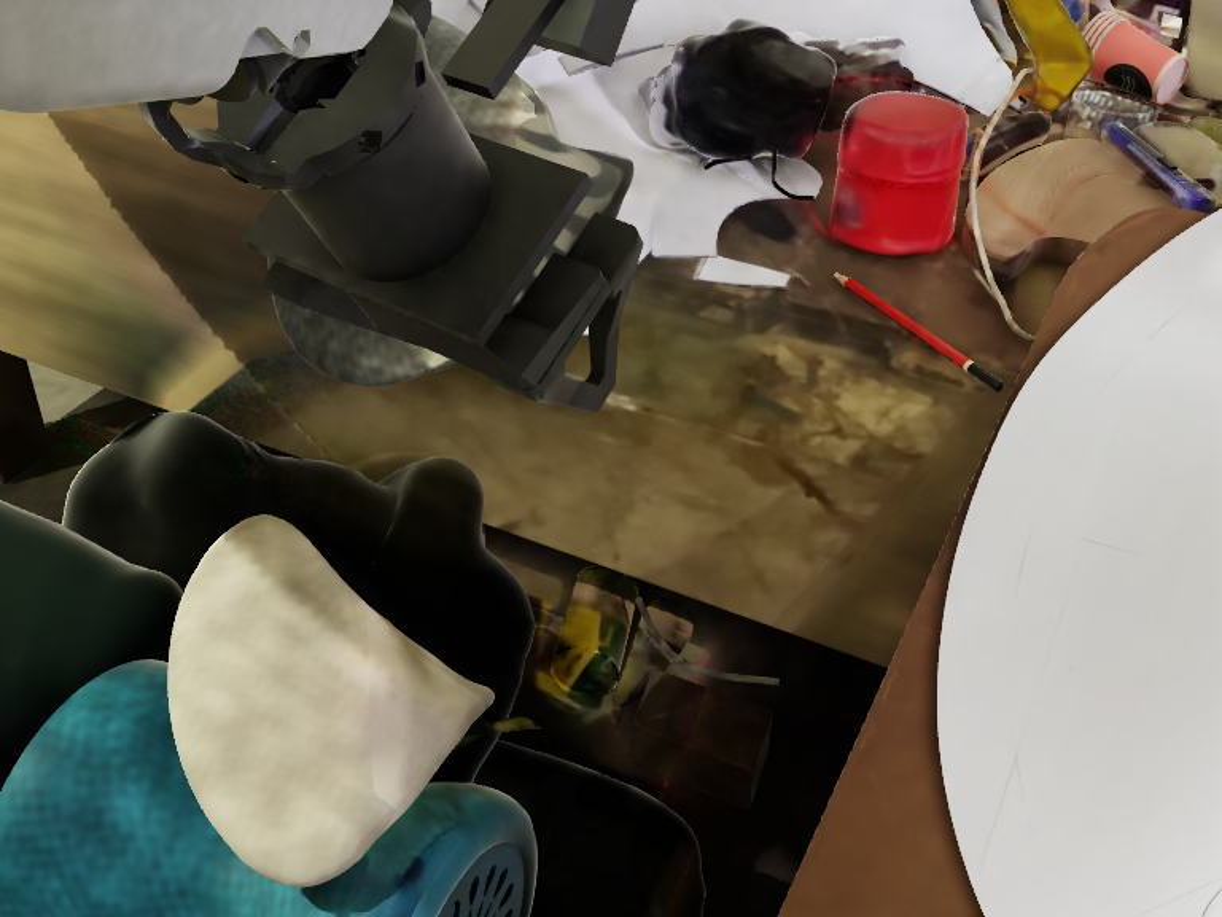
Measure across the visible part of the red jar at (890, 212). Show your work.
Physical size: about 8.2 cm
Opposite edges: (830, 210), (956, 215)
Apparent size = sqrt((956 - 830)^2 + (215 - 210)^2) = 126 px
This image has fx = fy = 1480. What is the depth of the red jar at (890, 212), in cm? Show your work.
Distance from the camera = focal length * physical size / apparent size = 1480 * 8.2 / 126 = 96.3 cm
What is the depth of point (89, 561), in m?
0.931
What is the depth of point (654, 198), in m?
1.025
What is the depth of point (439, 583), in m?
1.040
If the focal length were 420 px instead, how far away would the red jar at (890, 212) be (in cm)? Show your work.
Distance from the camera = focal length * physical size / apparent size = 420 * 8.2 / 126 = 27.3 cm
